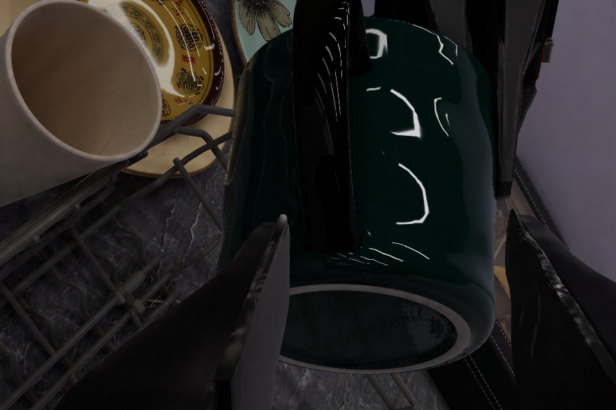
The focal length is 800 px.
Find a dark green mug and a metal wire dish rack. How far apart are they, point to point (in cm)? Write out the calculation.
Dark green mug: at (394, 179), depth ≈ 21.5 cm
Metal wire dish rack: at (49, 216), depth ≈ 38.7 cm
Gap in the image plane ≈ 16.0 cm
Depth gap = 38.7 − 21.5 = 17.2 cm
Straight-line distance = √(gap in the image plane² + depth gap²) = √(16.0² + 17.2²) = 23.5 cm
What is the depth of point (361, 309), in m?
0.224
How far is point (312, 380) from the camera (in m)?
0.630
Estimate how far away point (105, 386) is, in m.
0.109
